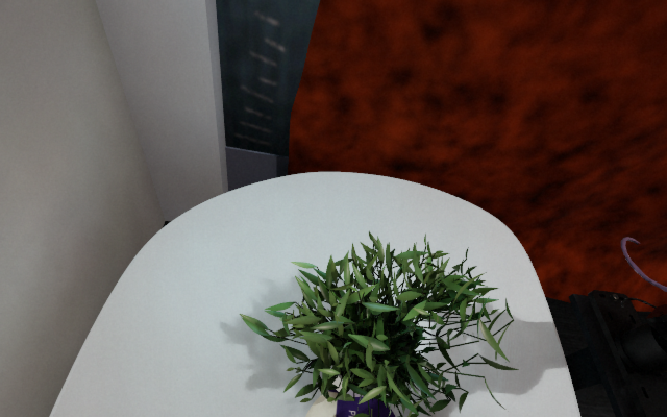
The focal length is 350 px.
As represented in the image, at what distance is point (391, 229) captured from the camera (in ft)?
2.075

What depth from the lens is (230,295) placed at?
1.654 feet

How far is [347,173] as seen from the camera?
700 millimetres

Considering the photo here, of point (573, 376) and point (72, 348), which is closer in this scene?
point (72, 348)

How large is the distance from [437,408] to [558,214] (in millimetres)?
690

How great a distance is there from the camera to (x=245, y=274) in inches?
20.78

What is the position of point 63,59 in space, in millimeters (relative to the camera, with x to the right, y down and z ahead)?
(-334, -183, 434)

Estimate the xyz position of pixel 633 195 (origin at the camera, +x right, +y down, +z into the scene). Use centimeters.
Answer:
(65.0, -2.8, 76.3)

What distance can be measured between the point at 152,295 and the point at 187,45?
36.9 centimetres

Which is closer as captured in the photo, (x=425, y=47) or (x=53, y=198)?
(x=53, y=198)

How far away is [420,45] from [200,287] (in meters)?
0.485

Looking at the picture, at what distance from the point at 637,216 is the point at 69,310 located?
1.125 m

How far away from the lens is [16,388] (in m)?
0.418

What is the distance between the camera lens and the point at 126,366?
0.427 meters

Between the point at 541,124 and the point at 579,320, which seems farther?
the point at 541,124

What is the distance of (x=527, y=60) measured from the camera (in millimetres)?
540

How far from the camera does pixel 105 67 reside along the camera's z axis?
1.748 feet
